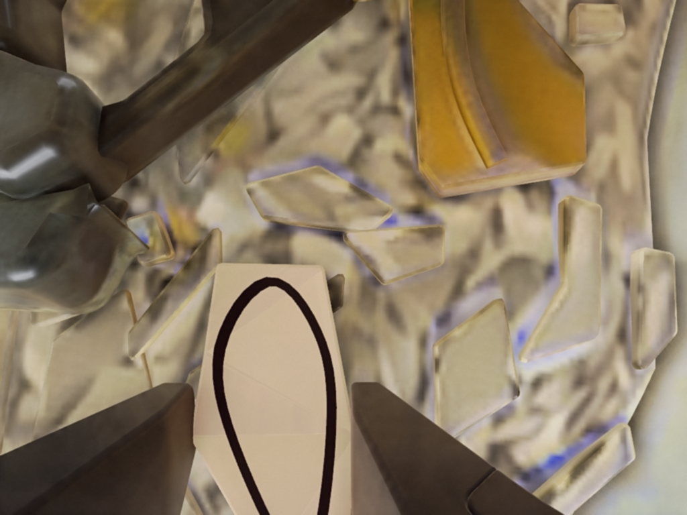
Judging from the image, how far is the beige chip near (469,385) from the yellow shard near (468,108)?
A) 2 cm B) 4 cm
B)
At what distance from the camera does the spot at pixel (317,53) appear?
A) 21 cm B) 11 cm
B)
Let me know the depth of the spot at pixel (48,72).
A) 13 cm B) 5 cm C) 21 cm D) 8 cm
D)
